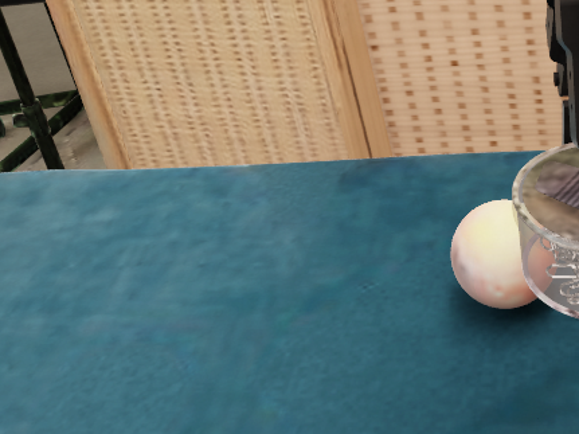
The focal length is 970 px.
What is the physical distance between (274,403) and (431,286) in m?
0.122

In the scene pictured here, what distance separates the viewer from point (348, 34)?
1.386 m

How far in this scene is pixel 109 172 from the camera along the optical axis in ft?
2.734

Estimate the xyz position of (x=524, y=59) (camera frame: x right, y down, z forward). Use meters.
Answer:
(0.330, -0.221, 1.325)

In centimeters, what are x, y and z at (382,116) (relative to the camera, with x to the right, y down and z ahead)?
(14.0, -15.3, 146.3)

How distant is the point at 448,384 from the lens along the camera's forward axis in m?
0.537

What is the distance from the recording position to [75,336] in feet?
2.164

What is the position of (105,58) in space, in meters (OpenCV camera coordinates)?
(-0.294, -0.259, 1.618)

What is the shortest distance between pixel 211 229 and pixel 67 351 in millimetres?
134

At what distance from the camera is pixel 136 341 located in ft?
2.097

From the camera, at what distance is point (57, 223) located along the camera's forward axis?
0.784m

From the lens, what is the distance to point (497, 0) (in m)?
1.285

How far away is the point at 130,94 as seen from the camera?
5.386ft

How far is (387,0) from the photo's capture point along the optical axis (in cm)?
134.6
